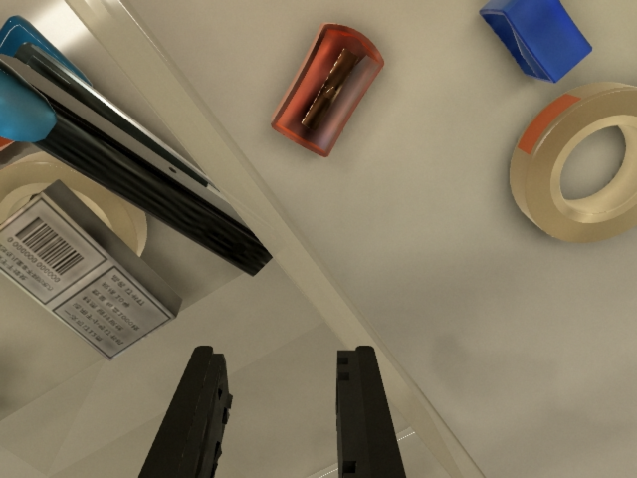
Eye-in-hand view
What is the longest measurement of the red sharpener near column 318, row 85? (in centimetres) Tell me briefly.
Around 3.4 cm, longest side.
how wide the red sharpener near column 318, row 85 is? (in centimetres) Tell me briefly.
Somewhere near 1.9 cm.
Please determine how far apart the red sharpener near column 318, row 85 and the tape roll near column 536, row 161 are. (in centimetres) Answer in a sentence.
It comes to 7.0 cm.
